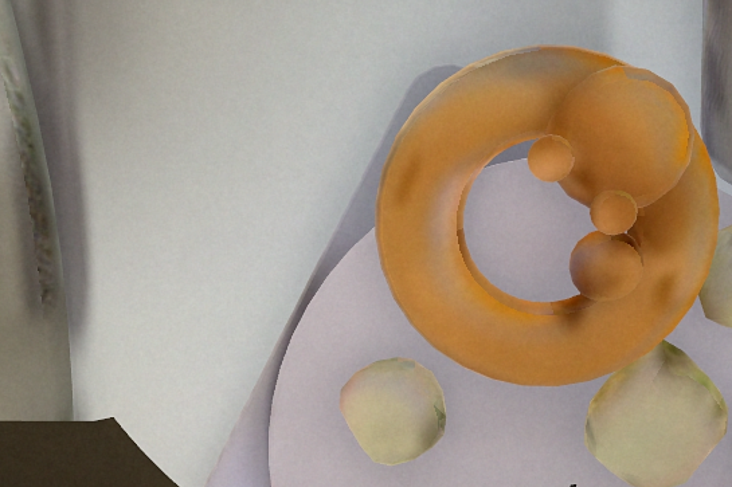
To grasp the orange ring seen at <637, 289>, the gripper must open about 61mm.
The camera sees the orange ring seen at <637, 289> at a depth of 143mm.
